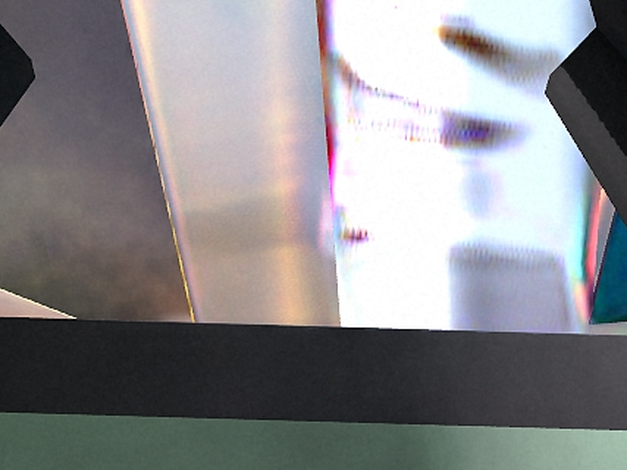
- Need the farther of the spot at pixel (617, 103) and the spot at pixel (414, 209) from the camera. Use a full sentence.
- Between the spot at pixel (617, 103) and the spot at pixel (414, 209), the object deeper in the scene is the spot at pixel (414, 209).
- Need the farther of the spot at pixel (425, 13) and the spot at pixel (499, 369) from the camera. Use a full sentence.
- Between the spot at pixel (425, 13) and the spot at pixel (499, 369), the object deeper in the scene is the spot at pixel (425, 13).
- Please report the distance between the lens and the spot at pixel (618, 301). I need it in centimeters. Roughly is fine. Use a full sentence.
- The camera depth at the spot at pixel (618, 301) is 25 centimeters.
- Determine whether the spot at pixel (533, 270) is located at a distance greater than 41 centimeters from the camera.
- nope
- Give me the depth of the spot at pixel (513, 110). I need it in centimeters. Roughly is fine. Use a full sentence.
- Relative to the camera, the spot at pixel (513, 110) sits at a depth of 24 centimeters.
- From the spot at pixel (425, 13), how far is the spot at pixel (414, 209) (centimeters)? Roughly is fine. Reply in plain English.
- Straight-line distance, the spot at pixel (425, 13) to the spot at pixel (414, 209): 7 centimeters.
